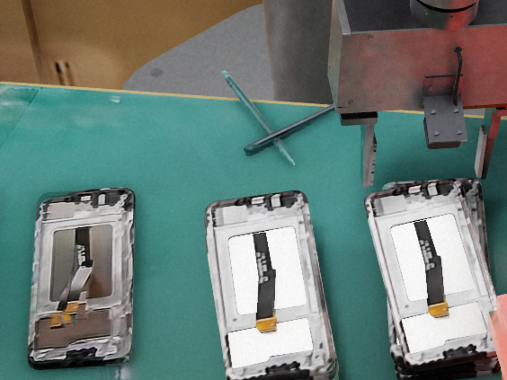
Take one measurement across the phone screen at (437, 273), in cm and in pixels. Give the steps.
Actual size ≈ 7.7 cm
Opposite edges: (384, 287), (485, 261)
Size in pixels = √((485 - 384)² + (287 - 261)²) = 104 px
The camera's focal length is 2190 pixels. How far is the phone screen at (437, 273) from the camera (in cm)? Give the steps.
Distance = focal length · actual size / size in pixels = 2190 · 7.7 / 104 = 162.1 cm
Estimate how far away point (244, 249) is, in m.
1.58
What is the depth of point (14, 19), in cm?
250.4
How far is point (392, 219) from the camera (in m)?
1.63
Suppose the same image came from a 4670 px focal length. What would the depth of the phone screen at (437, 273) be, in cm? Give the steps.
Distance = focal length · actual size / size in pixels = 4670 · 7.7 / 104 = 345.8 cm
